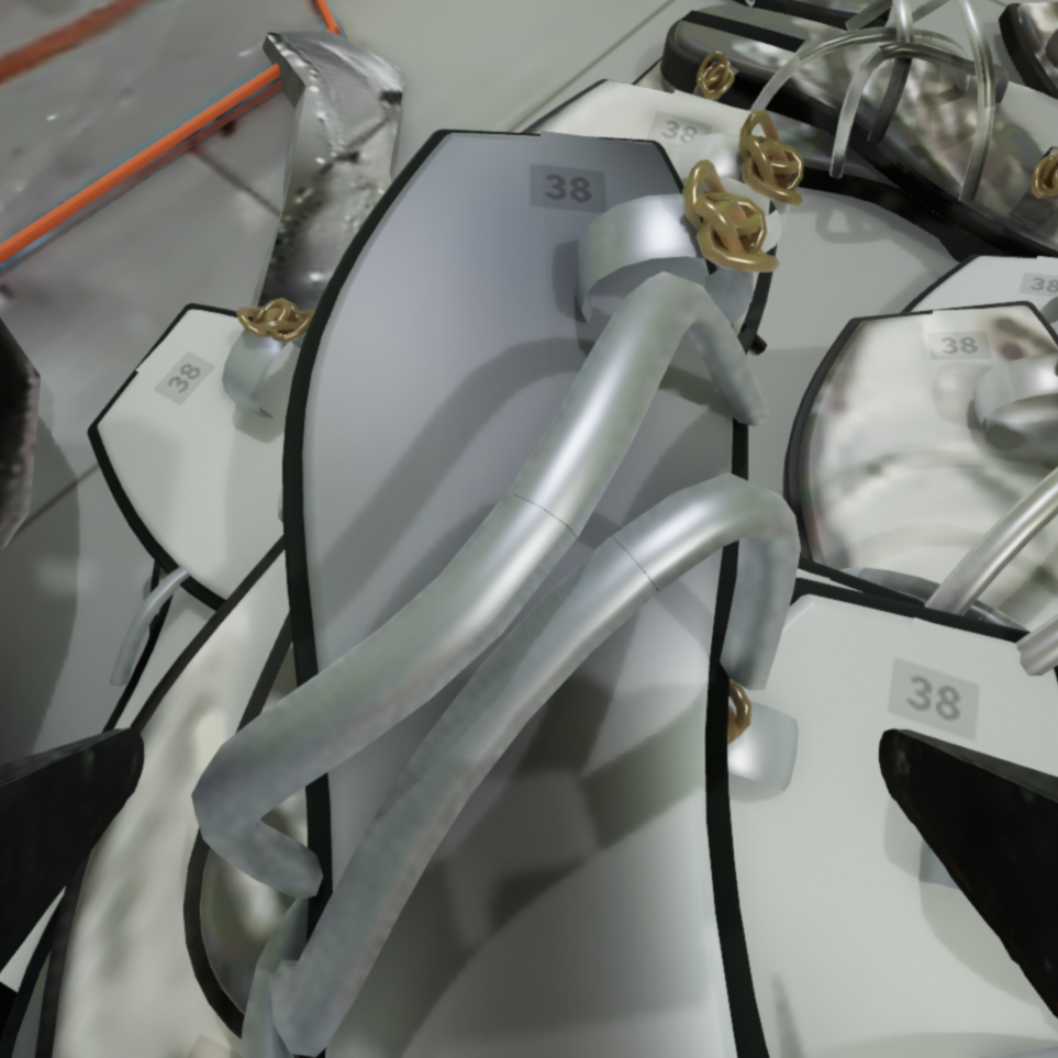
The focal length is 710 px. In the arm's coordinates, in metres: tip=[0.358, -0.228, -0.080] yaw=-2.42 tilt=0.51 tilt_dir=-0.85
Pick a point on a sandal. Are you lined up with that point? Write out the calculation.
Sandal: at (845, 167)
Where the gripper would land: (511, 724)
Offset right in the image ≈ 0.165 m
Offset up in the image ≈ 0.276 m
Image right, in the arm's axes = (cos(yaw), sin(yaw)) = (cos(-2.42), sin(-2.42)) = (-0.751, -0.661)
Image up, in the arm's axes = (-sin(yaw), cos(yaw)) = (0.661, -0.751)
Move = offset right × image right + offset up × image up = 0.165 × (-0.751, -0.661) + 0.276 × (0.661, -0.751) = (0.059, -0.316) m
New position = tip + move = (0.358, -0.228) + (0.059, -0.316) = (0.417, -0.544) m
Length of the move = √(0.059² + (-0.316)²) = 0.321 m
Lined up (within 0.02 m)? 0.321 ≥ 0.02, so no
